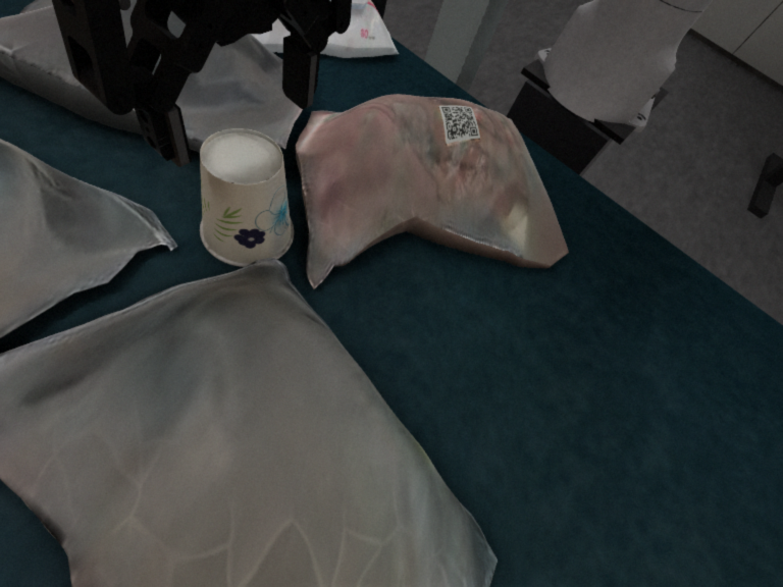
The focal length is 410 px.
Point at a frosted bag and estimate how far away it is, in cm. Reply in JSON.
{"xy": [440, 191], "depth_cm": 37.6}
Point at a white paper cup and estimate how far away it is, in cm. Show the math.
Position in the image: (232, 232)
Edge pixels: (246, 129), (246, 264)
Apparent span = 264 - 129 = 135 px
True span ≈ 9.8 cm
Depth = focal length · true span / apparent span = 410 · 9.8 / 135 = 29.8 cm
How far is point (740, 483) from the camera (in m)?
0.34
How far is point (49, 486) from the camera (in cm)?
20.7
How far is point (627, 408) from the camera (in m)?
0.35
